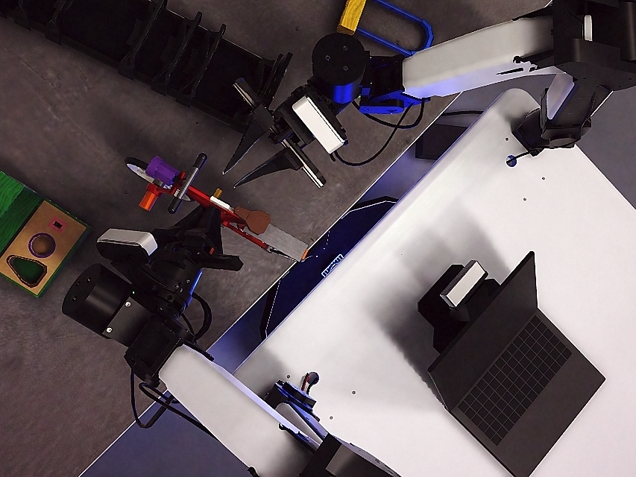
Q1. Tell me the distance from the camera to the saddle @ (259,226).
A1. 67.9 cm

Q2. Using depth, how far is point (215,372) from the laptop @ (528,404)?
A2. 59.4 cm

Q3. depth check: point (323,445) vs the shackle @ (428,39), which is farther
A3. the shackle @ (428,39)

Q4. Looking at this photo, what's the depth of the case @ (42,254)?
A4. 81.8 cm

Q5. depth of the laptop @ (528,404)
A5. 93.7 cm

Q6. What's the spatial distance between the saddle @ (259,226) and the case @ (42,254)?
A6. 34.0 cm

Q7. Which one is closer to the lens, point (578,350) or point (60,325), in this image?
A7. point (60,325)

Q8. What's the depth of point (215,372) in this frame?
A8. 54.4 cm

